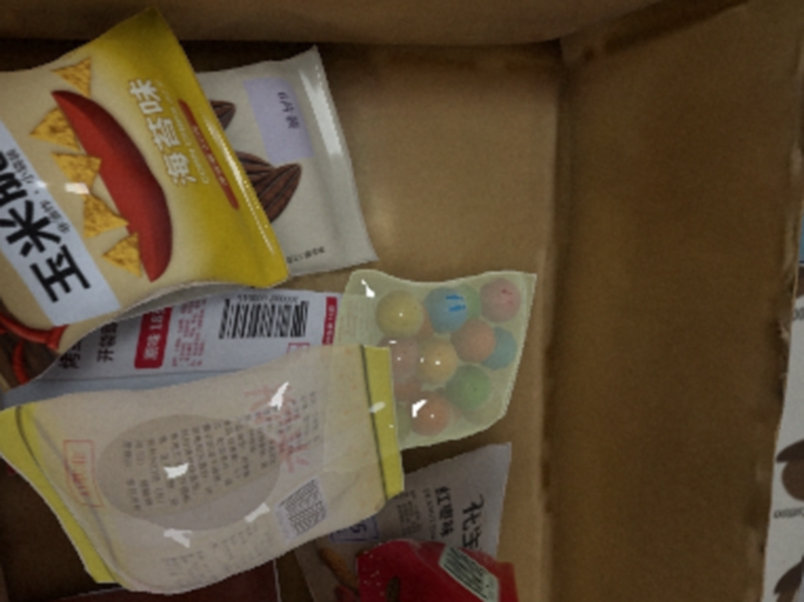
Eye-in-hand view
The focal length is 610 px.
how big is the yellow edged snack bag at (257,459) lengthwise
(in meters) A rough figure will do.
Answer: 0.12 meters
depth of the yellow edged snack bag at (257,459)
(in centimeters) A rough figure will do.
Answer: 20 centimeters
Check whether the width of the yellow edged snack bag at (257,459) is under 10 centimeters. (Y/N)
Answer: Y
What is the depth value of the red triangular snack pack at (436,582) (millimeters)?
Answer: 225 millimeters
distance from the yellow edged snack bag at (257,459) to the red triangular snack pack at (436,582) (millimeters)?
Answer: 84 millimeters
